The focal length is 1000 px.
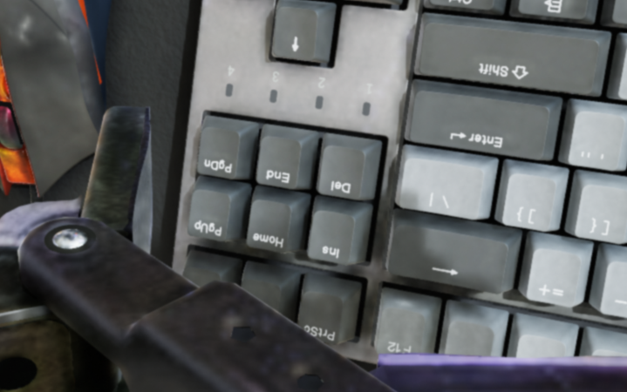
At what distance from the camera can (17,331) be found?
0.361ft

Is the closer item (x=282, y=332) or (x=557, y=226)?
(x=282, y=332)

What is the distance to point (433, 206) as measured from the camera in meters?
0.29

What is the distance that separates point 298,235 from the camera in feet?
0.98

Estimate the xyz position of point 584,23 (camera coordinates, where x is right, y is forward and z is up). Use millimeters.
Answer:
(73, 278, 47)

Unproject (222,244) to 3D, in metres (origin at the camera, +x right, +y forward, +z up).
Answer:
(-0.029, 0.313, -0.015)

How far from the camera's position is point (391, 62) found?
29.4cm

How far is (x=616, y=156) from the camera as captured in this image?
273 mm

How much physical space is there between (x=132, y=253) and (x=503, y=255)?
0.601 ft

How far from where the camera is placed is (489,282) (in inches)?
11.09

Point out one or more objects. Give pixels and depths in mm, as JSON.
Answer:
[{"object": "black mouse", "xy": [24, 98], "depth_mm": 317}]

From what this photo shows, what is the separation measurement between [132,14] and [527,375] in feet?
0.85

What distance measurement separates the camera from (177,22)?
33.0 cm

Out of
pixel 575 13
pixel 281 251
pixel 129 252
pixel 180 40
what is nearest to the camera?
pixel 129 252

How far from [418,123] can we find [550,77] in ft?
0.12

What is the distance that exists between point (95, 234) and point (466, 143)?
18.2 cm

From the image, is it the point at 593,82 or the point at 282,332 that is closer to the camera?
the point at 282,332

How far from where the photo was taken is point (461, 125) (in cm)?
28.2
